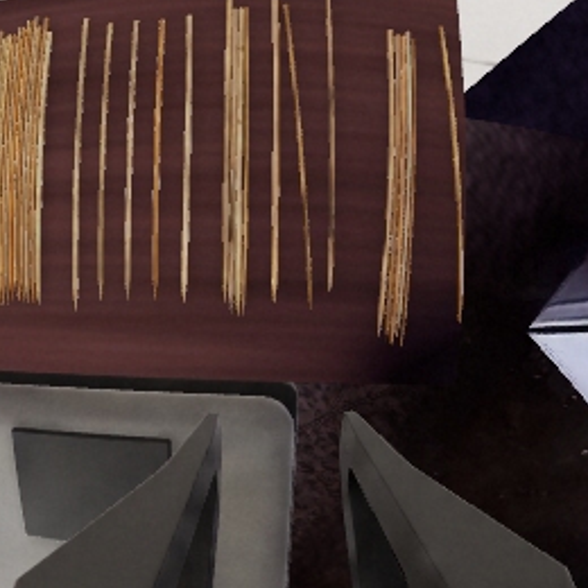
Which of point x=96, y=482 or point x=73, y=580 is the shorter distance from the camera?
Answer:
Point x=73, y=580.
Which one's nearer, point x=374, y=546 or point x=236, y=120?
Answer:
Point x=374, y=546.
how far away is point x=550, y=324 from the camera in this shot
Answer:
Approximately 62.0 centimeters.
